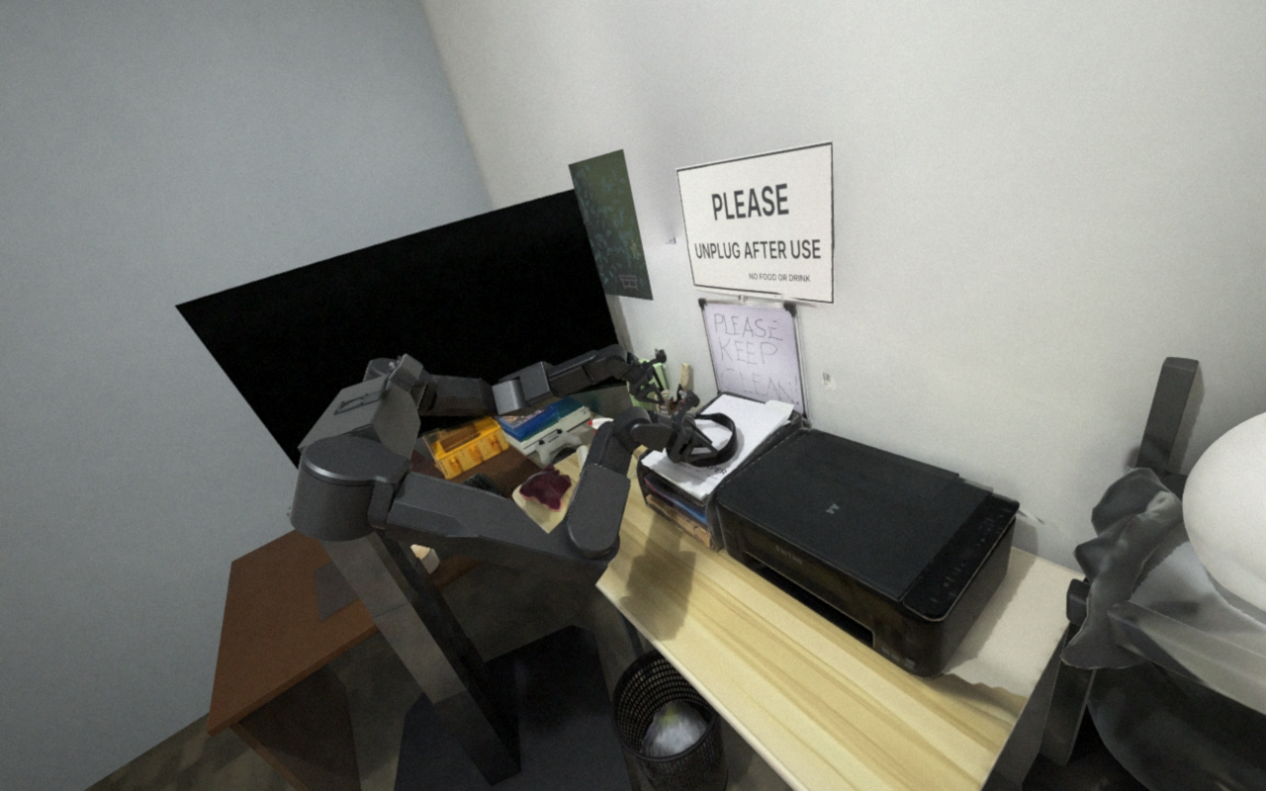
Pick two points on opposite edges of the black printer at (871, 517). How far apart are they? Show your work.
Physical size ≈ 34.8 cm
Edges: (811, 610), (910, 458)
Size in the image = √((910 − 811)² + (610 − 458)²) = 181 px
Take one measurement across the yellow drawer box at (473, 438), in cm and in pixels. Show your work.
Physical size ≈ 25.1 cm
Edges: (434, 458), (499, 426)
Size in the image = √((499 − 434)² + (458 − 426)²) = 72 px
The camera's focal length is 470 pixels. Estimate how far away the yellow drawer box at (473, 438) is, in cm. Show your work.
Depth = focal length × physical size / size in the image = 470 × 25.1 / 72 = 163.8 cm
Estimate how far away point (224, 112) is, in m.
1.569
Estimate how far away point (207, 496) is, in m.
1.773
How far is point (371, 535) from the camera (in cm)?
88.9
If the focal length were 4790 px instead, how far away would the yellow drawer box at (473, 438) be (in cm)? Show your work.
Depth = focal length × physical size / size in the image = 4790 × 25.1 / 72 = 1669.8 cm
